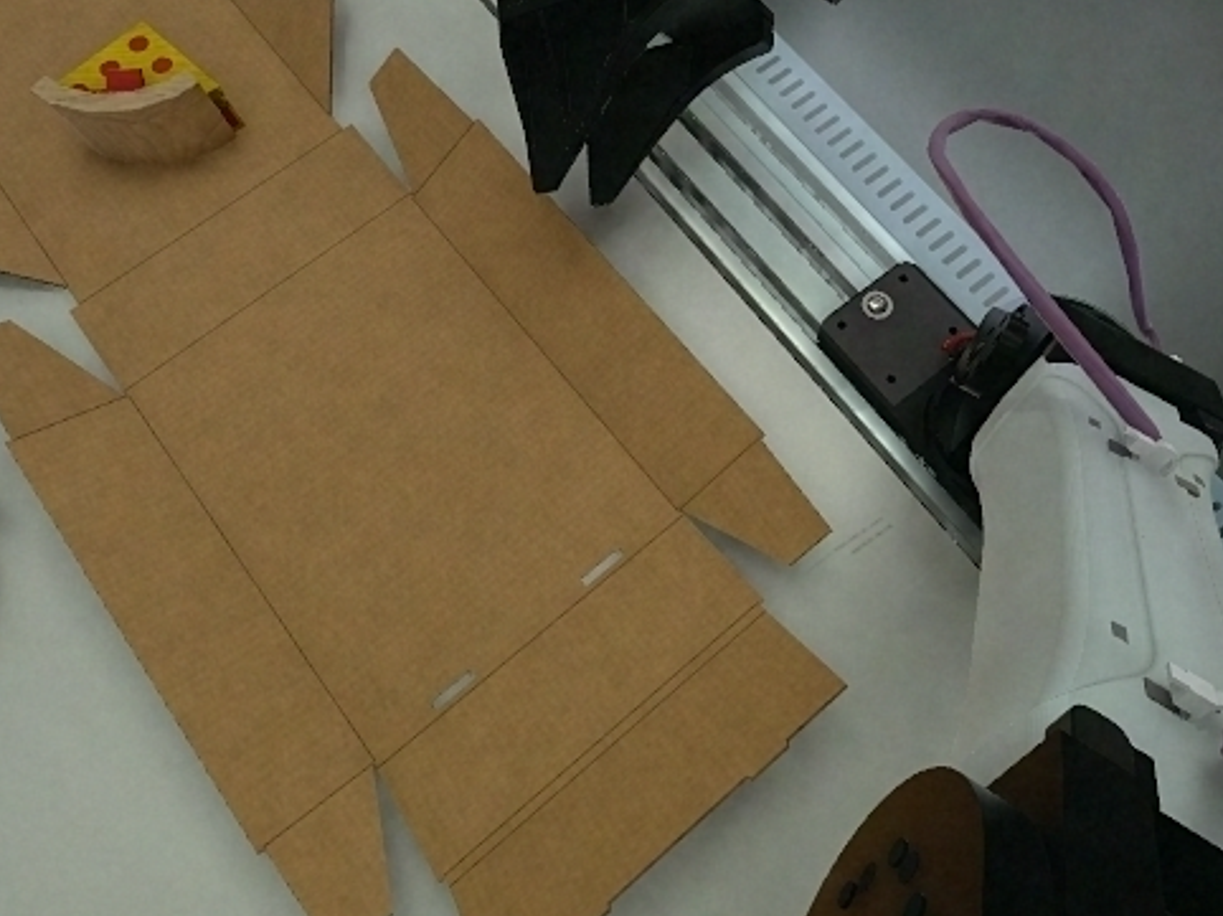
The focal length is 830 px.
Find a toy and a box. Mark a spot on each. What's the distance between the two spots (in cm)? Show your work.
Toy: at (120, 54), depth ~ 48.0 cm
Box: at (351, 404), depth ~ 45.5 cm
Difference across the image ~ 24.7 cm
Depth difference = 48.0 - 45.5 = 2.5 cm
Total distance = sqrt(difference across the image**2 + depth difference**2) = sqrt(24.7**2 + 2.5**2) = 24.8 cm
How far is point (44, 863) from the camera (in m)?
0.394
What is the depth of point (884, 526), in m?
0.433
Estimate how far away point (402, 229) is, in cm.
48.5
